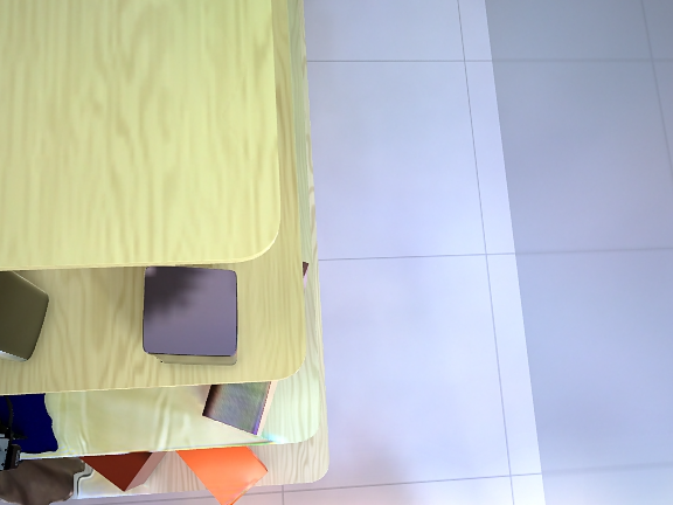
Find the distance between the dark tea tin @ [20, 299] and the camera. (Unit: centimetres)
100.3
Can you measure the dark tea tin @ [20, 299] to the spot at [14, 277]? (Unit: centimetres)
4.7
Give me the direct distance from the spot at [296, 341] to the spot at [113, 297]. (Unit: centimetres)
28.8
